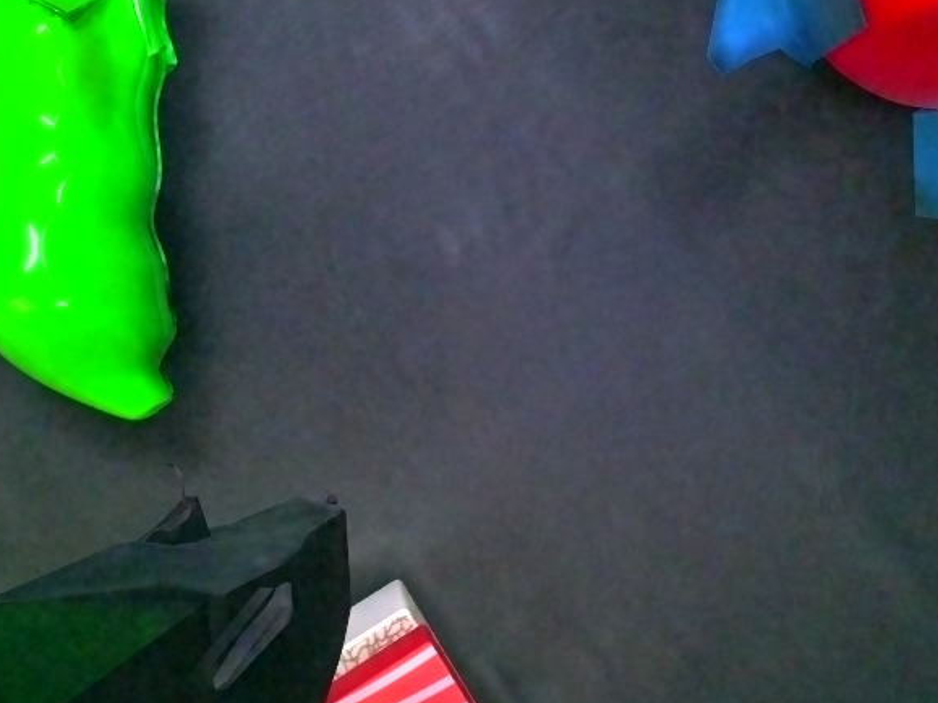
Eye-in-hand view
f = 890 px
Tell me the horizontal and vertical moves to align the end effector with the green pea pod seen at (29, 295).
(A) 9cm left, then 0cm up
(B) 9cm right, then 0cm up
(A)
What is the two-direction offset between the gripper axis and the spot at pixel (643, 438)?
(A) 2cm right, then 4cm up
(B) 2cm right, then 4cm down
(B)
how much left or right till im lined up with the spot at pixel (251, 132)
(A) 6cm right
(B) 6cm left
(B)
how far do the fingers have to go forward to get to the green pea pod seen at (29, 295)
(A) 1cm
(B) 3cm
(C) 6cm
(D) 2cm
(C)
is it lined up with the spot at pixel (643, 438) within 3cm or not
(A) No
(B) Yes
(A)
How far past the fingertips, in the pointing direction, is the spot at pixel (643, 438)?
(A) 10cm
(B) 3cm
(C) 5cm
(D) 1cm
(A)
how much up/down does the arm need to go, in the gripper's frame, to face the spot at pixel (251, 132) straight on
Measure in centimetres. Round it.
2cm up
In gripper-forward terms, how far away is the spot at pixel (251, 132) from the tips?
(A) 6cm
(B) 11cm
(B)
